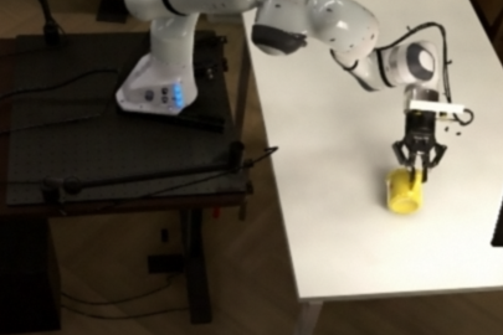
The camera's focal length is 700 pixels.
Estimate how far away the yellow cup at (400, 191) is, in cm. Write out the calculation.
Actual span ≈ 8.6 cm
Opposite edges: (387, 191), (421, 191)
Apparent span = 421 - 387 = 34 px
Distance = focal length * actual span / apparent span = 700 * 8.6 / 34 = 177.1 cm
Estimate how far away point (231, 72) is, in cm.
322.7
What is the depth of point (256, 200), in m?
2.790
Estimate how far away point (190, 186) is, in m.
1.797
